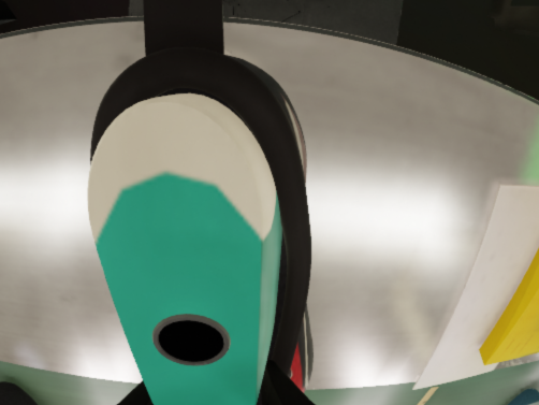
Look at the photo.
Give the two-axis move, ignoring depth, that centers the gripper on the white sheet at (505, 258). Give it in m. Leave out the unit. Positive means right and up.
(0.185, 0.008)
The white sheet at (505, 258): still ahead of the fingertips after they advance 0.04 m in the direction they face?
yes
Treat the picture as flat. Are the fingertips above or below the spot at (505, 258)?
below
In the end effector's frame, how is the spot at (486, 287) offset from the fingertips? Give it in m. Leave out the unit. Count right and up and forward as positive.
(0.180, -0.015, 0.076)
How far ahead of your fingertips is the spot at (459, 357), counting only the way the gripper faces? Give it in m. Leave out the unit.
0.093
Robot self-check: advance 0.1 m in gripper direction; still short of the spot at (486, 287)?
no
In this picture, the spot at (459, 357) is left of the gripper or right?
right
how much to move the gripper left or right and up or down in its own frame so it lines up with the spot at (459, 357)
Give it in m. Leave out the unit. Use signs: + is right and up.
(0.195, -0.092)
